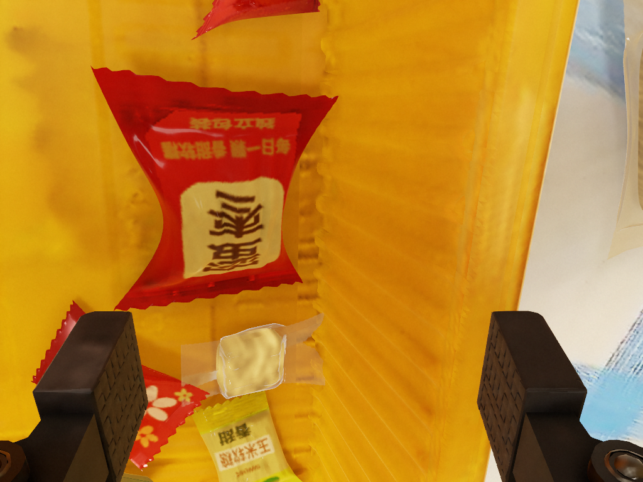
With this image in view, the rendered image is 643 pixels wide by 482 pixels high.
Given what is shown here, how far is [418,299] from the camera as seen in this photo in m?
0.142

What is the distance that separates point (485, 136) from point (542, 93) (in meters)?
0.012

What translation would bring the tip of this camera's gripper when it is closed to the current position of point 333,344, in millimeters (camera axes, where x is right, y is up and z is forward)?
(5, -13, 100)

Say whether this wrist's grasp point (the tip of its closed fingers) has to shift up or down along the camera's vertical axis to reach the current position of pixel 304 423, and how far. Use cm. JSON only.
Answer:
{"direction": "down", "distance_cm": 4.5}

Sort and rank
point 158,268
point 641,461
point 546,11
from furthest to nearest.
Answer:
point 158,268 → point 546,11 → point 641,461

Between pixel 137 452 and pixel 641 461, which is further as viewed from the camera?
pixel 137 452

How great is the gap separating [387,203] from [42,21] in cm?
9.5

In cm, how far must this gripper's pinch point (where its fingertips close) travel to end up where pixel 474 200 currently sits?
5.1

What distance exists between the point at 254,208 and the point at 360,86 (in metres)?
0.041

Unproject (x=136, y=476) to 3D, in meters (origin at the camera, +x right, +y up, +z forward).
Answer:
(-0.061, -0.077, 0.198)

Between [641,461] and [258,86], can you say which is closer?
[641,461]

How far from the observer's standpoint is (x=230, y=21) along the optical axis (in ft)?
0.467

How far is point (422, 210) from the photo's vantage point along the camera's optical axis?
13.6cm

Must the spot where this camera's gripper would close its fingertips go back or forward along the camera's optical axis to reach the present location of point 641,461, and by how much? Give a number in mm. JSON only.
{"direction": "back", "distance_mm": 26}

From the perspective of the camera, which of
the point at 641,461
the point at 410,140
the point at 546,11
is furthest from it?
the point at 410,140

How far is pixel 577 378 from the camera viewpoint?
0.248ft

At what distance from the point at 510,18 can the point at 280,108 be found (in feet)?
0.183

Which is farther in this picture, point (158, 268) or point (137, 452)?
point (137, 452)

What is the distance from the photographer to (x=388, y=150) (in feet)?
0.477

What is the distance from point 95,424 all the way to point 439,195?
0.269ft

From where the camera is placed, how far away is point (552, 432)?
73 mm

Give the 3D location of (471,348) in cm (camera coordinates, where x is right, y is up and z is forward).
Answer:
(3.3, -2.3, 13.1)

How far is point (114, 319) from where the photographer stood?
86 mm

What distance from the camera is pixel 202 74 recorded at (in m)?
0.158

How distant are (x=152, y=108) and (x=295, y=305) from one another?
0.082 metres

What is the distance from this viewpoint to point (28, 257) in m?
0.169

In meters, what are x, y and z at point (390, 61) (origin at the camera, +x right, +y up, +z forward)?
(0.016, 0.041, 0.138)
